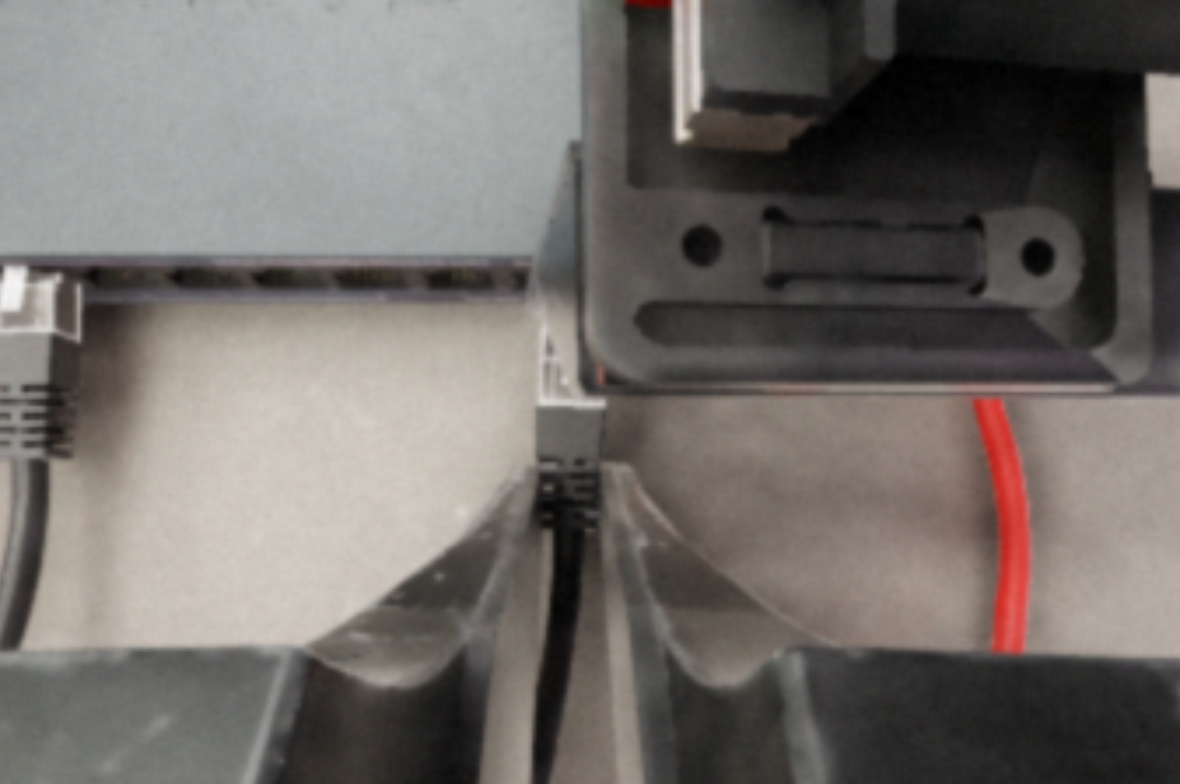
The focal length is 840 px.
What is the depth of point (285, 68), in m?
0.144
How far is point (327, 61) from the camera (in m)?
0.145
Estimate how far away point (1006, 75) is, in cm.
7.4
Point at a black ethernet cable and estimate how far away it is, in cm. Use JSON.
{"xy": [29, 491], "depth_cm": 14.3}
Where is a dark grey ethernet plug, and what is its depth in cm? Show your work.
Location: (19, 309)
Endpoints: (31, 270), (31, 458)
Span in pixels = 458 − 270 = 188 px
Actual span ≈ 3.3 cm
Depth = focal length × actual span / span in pixels = 840 × 3.3 / 188 = 14.7 cm
